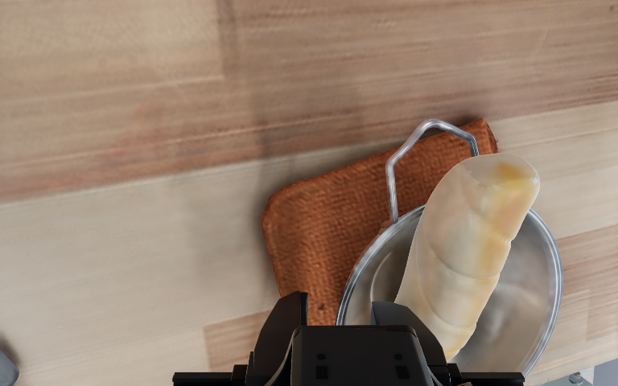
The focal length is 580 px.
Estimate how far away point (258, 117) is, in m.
0.202
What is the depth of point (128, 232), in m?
0.197
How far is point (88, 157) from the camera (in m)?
0.186
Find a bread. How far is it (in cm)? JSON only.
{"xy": [486, 213], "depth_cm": 17.1}
